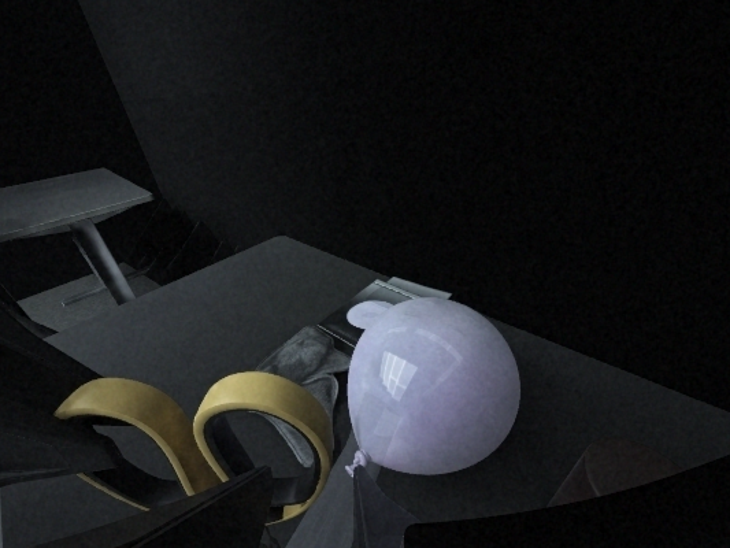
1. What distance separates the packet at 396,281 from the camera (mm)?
630 mm.
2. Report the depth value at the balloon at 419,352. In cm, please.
26.9 cm.
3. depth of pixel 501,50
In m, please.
0.627 m.
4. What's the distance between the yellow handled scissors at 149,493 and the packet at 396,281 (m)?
0.538 m.
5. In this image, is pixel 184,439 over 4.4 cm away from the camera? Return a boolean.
True
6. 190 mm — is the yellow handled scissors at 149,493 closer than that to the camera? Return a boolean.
True
